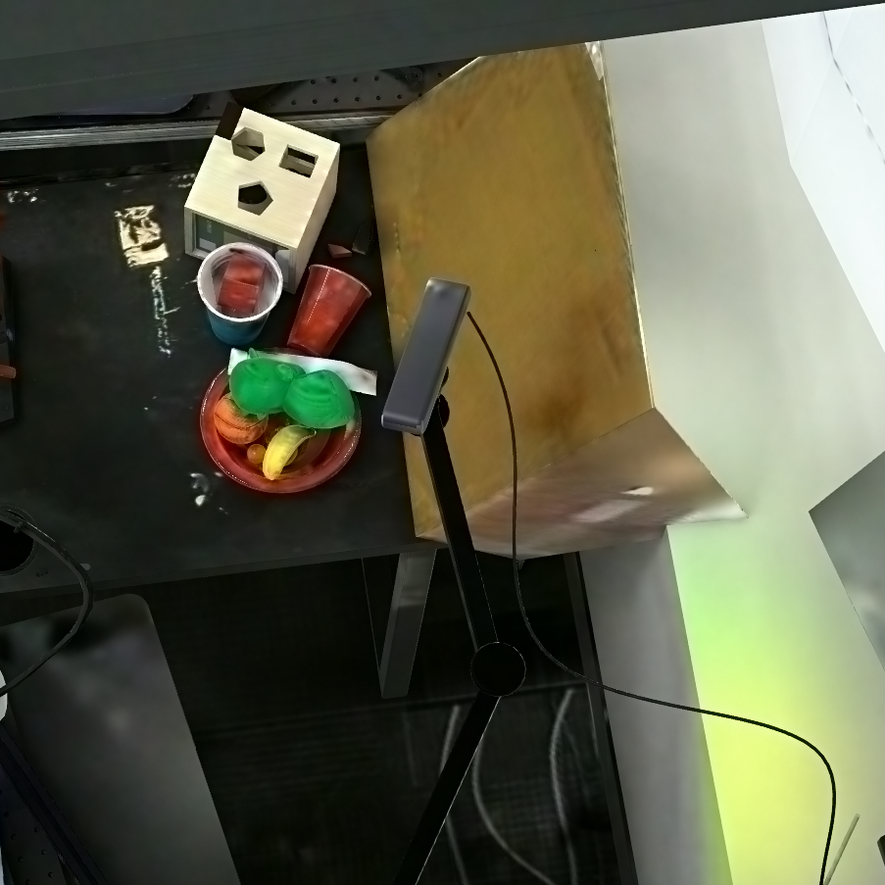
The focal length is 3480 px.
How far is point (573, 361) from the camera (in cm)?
380.7
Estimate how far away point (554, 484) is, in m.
3.878
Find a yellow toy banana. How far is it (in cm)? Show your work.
Location: (271, 462)
Edge pixels: (263, 471), (302, 426)
Apparent size = sqrt((302 - 263)**2 + (471 - 426)**2) = 60 px
Real size ~ 6.8 cm
Depth = focal length * real size / apparent size = 3480 * 6.8 / 60 = 394.4 cm
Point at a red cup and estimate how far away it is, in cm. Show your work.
Location: (317, 321)
Edge pixels: (300, 305), (351, 320)
Apparent size = sqrt((351 - 300)**2 + (320 - 305)**2) = 53 px
Real size ~ 6.3 cm
Depth = focal length * real size / apparent size = 3480 * 6.3 / 53 = 413.7 cm
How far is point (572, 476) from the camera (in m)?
3.863
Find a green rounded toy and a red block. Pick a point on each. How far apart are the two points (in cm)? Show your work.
Green rounded toy: at (261, 374), depth ~ 392.0 cm
Red block: at (243, 297), depth ~ 399.1 cm
Gap in the image plane ~ 9.4 cm
Depth gap = 399.1 - 392.0 = 7.1 cm
Straight-line distance = sqrt(gap in the image plane**2 + depth gap**2) = sqrt(9.4**2 + 7.1**2) = 11.8 cm
